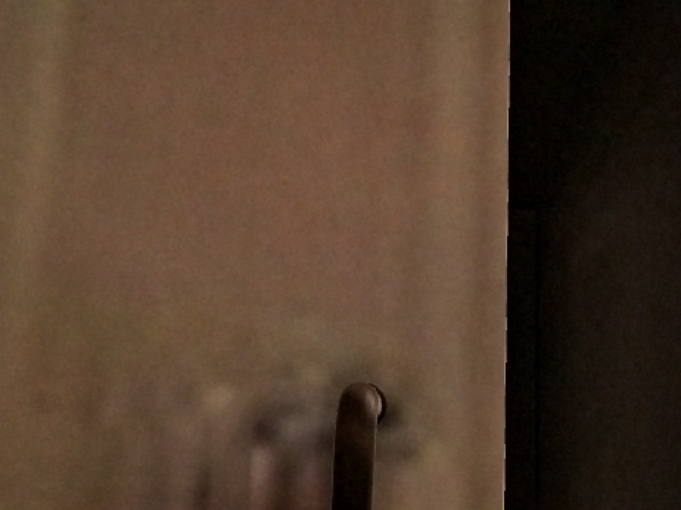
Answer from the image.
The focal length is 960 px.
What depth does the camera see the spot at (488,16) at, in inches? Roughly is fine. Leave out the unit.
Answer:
9
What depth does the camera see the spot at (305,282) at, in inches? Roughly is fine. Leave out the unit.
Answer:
9
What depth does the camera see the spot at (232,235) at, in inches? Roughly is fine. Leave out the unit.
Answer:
9
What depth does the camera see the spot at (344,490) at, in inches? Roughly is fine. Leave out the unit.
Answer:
7
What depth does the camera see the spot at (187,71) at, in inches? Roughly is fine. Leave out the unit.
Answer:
9
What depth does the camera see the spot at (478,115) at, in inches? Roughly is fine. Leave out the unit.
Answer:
9
